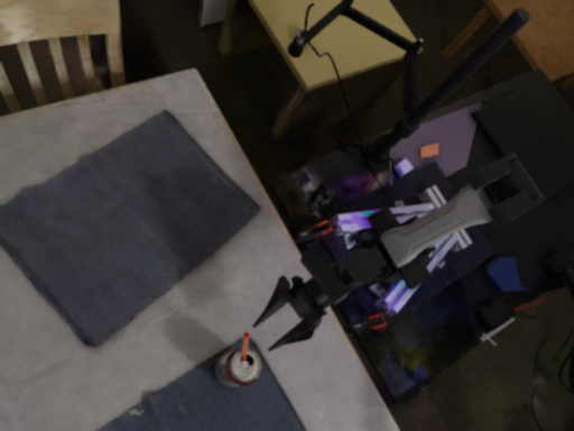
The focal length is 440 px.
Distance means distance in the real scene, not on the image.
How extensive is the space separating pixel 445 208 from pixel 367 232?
1.173 ft

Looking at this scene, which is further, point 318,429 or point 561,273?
point 561,273

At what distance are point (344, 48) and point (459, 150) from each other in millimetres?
671

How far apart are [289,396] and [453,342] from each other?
45.1 cm

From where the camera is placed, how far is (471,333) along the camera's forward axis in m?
1.12

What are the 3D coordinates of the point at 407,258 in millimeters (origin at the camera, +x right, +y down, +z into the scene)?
(207, 74, 762)

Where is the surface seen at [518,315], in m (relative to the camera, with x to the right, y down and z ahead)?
(1.100, 0.477, 2.109)

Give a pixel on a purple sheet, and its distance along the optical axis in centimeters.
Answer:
(452, 154), 131.9 centimeters

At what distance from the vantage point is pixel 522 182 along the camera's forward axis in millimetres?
701

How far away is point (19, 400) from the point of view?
754 mm

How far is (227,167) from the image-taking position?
1040 millimetres

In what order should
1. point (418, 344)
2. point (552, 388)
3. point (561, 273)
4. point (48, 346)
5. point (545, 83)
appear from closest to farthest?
point (48, 346)
point (418, 344)
point (561, 273)
point (545, 83)
point (552, 388)

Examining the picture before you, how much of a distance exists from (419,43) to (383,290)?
0.62 m

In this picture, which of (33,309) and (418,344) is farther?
(418,344)

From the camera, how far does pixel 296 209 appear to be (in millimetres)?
1084

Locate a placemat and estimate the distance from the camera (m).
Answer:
[74, 244], 0.869 m

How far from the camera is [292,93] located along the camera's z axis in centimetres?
214.8

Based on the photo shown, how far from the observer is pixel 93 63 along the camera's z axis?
6.114ft

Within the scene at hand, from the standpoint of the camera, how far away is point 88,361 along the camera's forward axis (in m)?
0.81
